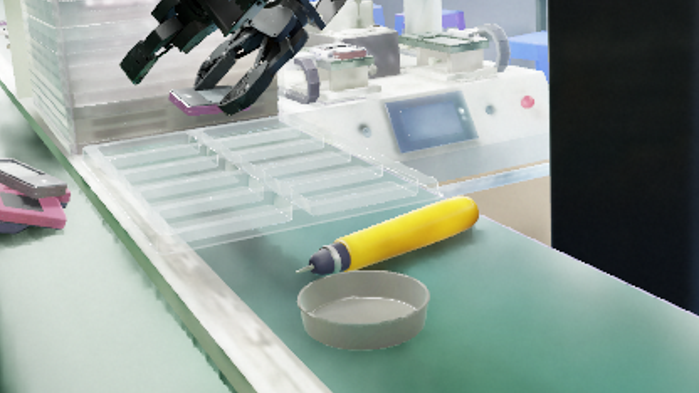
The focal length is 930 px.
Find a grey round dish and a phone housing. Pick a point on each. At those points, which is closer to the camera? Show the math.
Grey round dish: pixel (338, 316), depth ≈ 76.0 cm
Phone housing: pixel (202, 104), depth ≈ 122.6 cm
Comparison: 76.0 < 122.6
Closer to the camera: grey round dish
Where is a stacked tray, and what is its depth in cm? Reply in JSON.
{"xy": [96, 108], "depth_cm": 133.5}
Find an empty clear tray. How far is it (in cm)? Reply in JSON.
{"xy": [143, 182], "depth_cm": 118.2}
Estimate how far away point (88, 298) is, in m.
0.90
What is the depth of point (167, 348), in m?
0.78
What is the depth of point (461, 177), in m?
1.63
